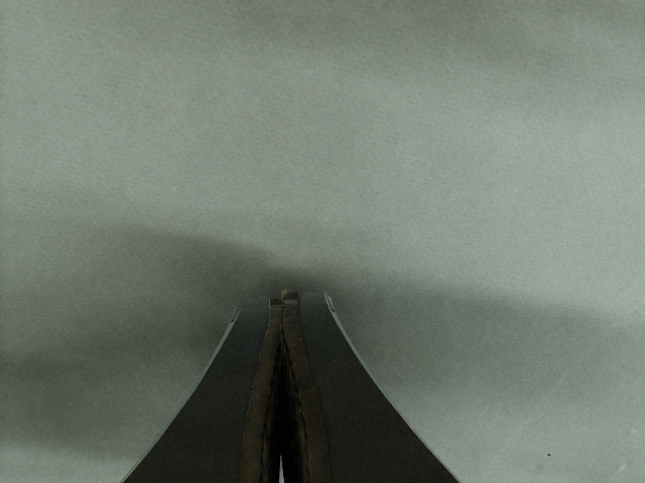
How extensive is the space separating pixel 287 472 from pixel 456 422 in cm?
6.1

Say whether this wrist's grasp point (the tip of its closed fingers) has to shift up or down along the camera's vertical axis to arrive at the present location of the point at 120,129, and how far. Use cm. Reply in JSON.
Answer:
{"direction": "up", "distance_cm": 3.4}

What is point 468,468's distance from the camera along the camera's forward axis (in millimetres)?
131

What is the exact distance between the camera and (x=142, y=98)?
0.289 feet

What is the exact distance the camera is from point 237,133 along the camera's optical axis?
0.09 metres

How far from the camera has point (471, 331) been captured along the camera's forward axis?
0.11 metres

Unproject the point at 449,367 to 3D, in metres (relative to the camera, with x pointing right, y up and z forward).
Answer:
(0.026, -0.026, 0.117)

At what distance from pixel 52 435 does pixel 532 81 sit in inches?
4.50

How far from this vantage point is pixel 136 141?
91 mm

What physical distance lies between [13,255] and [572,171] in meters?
0.10

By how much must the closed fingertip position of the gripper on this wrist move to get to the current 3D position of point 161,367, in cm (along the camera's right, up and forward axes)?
(-2.5, -0.9, 2.3)

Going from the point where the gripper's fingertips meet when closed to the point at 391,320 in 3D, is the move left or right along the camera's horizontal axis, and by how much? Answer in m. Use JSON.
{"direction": "right", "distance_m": 0.019}

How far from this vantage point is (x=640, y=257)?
107 millimetres

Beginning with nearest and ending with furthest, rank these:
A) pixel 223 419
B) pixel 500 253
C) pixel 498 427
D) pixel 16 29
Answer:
pixel 223 419 < pixel 16 29 < pixel 500 253 < pixel 498 427

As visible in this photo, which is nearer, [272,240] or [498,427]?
[272,240]

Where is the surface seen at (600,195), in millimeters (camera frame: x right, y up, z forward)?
(48, 8, 100)

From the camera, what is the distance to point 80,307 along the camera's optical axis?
0.345ft

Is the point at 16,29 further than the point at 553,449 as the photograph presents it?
No

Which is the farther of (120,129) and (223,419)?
(120,129)

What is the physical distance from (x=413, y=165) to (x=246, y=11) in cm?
3.6

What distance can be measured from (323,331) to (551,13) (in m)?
0.06

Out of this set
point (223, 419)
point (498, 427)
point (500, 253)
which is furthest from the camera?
point (498, 427)

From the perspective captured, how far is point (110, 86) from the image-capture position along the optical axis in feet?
0.28

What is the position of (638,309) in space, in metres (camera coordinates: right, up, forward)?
(0.062, -0.013, 0.112)

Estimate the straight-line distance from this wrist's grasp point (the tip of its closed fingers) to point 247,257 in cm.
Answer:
1.9

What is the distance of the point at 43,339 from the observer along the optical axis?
0.11 meters
